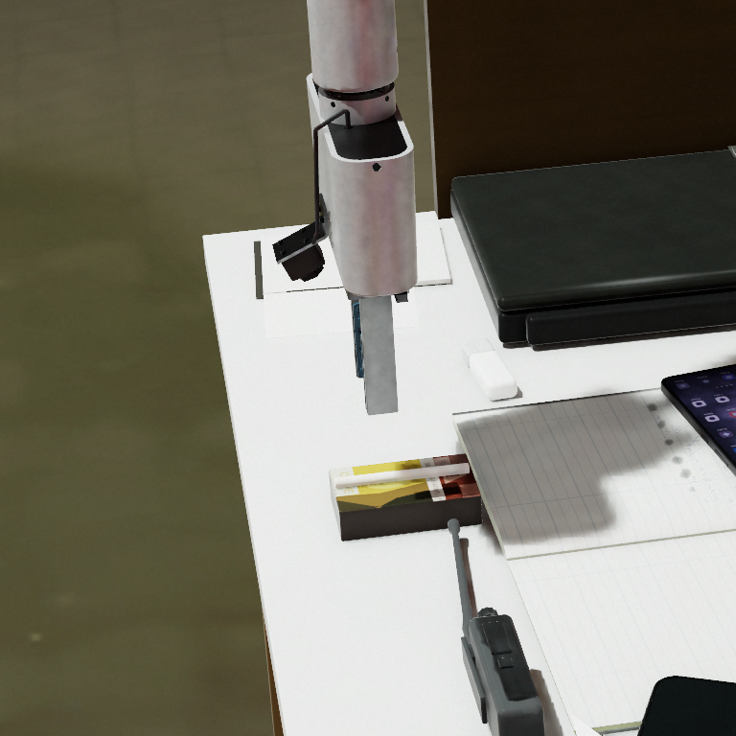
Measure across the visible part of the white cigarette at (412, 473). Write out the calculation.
True size ~ 8.8 cm
Opposite edges: (334, 483), (469, 467)
Size in the image = sqrt((469 - 334)**2 + (483 - 467)**2) = 136 px
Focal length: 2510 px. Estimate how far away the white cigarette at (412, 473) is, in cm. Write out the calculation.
Depth = focal length * true size / size in the image = 2510 * 8.8 / 136 = 162.4 cm
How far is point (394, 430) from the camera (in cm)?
174.1
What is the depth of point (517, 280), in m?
1.852
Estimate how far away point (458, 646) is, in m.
1.493
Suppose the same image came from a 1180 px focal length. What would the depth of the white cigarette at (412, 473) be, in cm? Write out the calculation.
Depth = focal length * true size / size in the image = 1180 * 8.8 / 136 = 76.4 cm
